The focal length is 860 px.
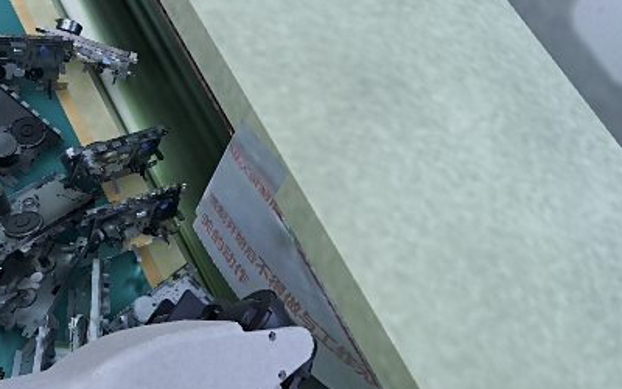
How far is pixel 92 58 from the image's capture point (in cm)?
109.4

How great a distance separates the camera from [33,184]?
1.017 m

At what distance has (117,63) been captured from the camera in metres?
1.094

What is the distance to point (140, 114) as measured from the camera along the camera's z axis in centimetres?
114.3

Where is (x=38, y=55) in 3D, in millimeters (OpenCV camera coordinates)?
(-323, -167, 1047)

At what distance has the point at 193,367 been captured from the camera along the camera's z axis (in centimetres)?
61.5

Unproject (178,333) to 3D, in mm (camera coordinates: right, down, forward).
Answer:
(-91, 96, 614)

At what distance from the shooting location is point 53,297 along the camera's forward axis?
0.906 m

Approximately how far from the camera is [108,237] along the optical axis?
0.971 metres

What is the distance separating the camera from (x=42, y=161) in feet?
3.431

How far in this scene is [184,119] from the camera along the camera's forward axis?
1162 mm
